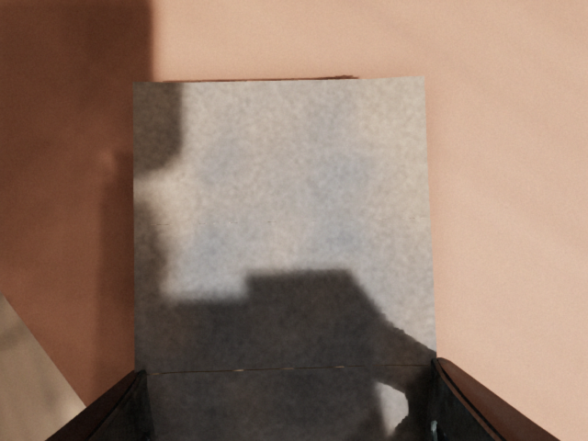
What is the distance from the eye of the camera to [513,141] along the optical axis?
122 millimetres

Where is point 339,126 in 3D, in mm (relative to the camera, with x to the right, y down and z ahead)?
(10, -20, 96)

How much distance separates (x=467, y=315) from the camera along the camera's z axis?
127 millimetres

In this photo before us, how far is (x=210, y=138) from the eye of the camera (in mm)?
96

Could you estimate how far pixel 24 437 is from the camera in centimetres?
30.7

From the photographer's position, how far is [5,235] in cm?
12.1

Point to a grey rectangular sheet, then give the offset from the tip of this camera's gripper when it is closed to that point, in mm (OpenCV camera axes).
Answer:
(330,268), offset (9, -26, 0)

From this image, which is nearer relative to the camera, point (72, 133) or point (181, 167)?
point (181, 167)

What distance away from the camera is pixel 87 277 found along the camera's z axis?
0.123 m

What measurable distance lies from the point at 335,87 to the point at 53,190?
0.080 meters

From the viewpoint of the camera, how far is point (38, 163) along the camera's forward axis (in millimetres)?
119

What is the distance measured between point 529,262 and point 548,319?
0.018 metres

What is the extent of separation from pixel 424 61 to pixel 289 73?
0.118 feet

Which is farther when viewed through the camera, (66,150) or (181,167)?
(66,150)

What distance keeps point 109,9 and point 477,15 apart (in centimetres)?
9.6

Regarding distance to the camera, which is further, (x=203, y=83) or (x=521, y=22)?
(x=521, y=22)

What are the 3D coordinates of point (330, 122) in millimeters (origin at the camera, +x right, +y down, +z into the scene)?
(8, -21, 96)

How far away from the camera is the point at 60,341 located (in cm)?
12.5
